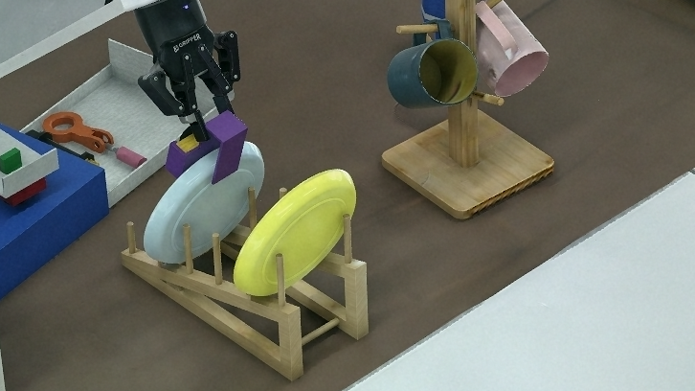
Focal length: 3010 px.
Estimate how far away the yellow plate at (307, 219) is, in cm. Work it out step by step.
True span: about 18.1 cm
Edge pixels: (240, 290), (352, 178)
Span in pixels = sqrt((352 - 240)^2 + (290 - 178)^2) = 158 px
Distance from the camera = focal length * true span / span in pixels = 3010 * 18.1 / 158 = 344.8 cm
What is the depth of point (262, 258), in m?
3.408
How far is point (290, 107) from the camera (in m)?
3.936
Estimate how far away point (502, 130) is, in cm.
383.8
